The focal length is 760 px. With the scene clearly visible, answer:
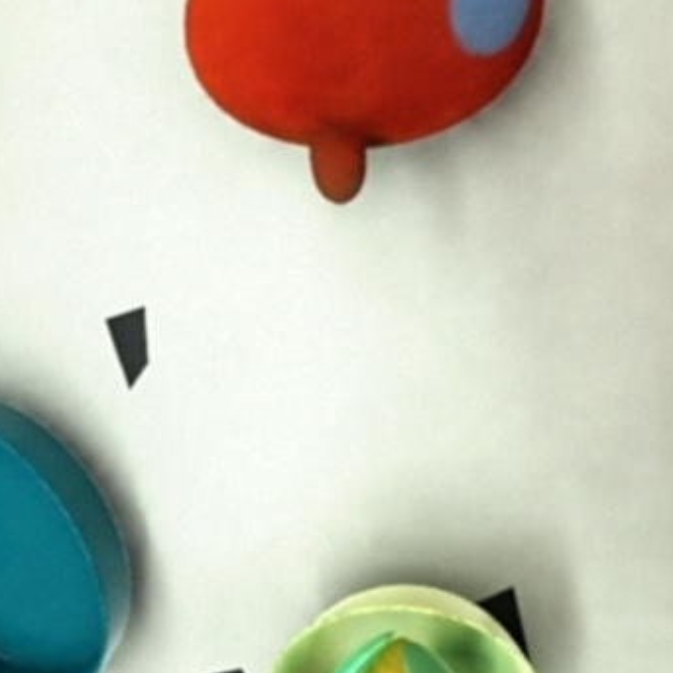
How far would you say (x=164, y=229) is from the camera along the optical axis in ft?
0.72

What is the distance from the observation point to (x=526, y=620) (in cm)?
22.2

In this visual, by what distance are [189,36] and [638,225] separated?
12.6cm

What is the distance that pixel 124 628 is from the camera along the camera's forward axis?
0.828 feet

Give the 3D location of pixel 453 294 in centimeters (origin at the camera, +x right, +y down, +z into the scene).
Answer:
(3.2, -1.2, 20.6)

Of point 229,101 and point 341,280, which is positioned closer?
point 229,101

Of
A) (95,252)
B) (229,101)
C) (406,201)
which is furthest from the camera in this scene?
(95,252)

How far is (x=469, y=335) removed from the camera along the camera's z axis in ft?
0.68

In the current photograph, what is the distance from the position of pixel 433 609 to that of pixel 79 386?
0.13 m

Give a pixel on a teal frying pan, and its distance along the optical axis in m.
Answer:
(18, 563), 0.253 m

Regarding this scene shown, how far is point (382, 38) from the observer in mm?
135

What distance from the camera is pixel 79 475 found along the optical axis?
9.12 inches

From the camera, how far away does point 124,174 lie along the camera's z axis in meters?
0.22

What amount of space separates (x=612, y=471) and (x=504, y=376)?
0.04m

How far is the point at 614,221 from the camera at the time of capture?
0.635 feet

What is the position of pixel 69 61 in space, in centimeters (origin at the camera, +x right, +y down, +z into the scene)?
(-8.5, -8.3, 21.6)

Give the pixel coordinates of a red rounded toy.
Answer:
(353, 54)

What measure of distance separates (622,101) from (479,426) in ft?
0.33
